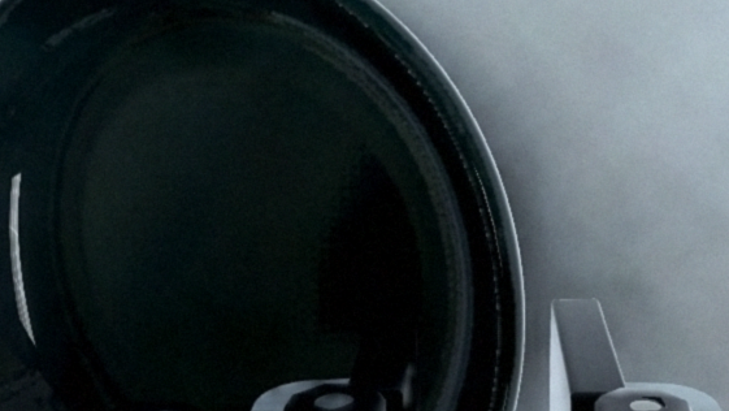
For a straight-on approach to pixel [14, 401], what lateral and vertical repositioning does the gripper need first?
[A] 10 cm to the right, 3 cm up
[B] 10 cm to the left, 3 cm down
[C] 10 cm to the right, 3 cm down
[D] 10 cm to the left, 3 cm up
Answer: B
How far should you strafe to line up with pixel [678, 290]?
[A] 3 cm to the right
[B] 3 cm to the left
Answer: A
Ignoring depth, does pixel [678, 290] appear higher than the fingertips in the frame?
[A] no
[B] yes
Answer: B
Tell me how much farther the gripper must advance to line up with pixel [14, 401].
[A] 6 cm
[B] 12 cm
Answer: A
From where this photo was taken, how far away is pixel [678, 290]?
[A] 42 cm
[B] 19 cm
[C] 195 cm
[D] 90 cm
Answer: B
